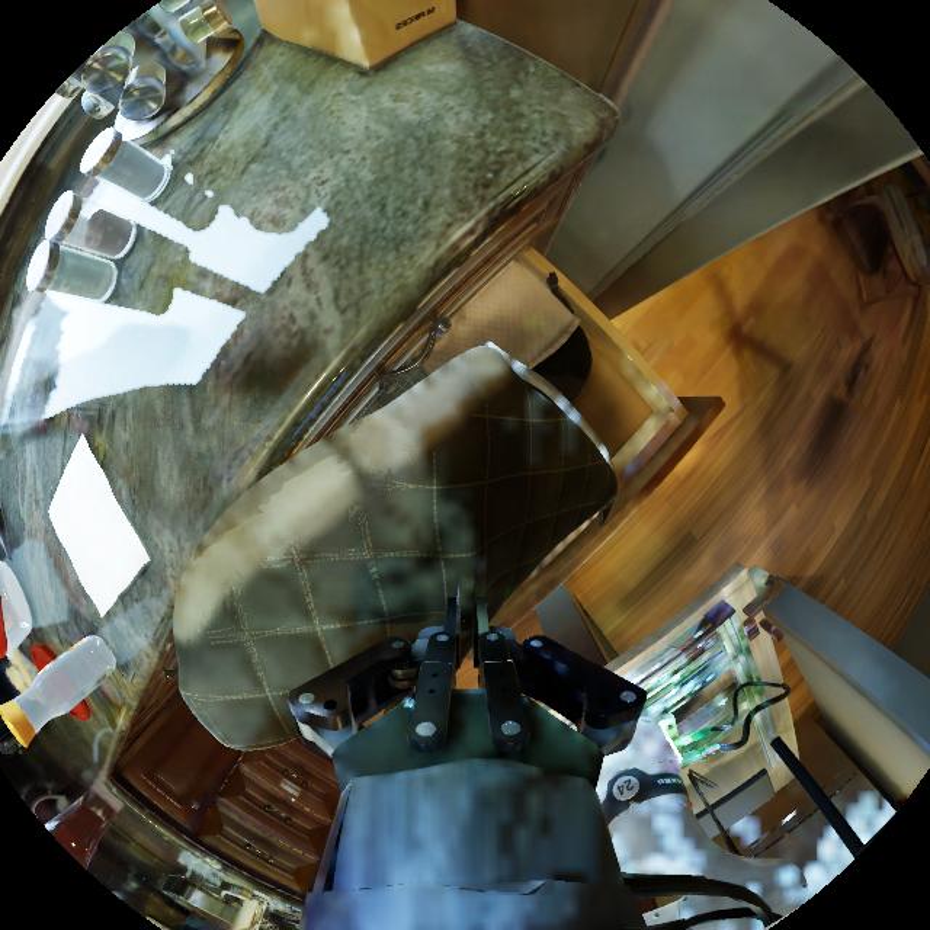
**What is the current distance between the fingertips and the white paper napkin at (74, 518)?**
438 mm

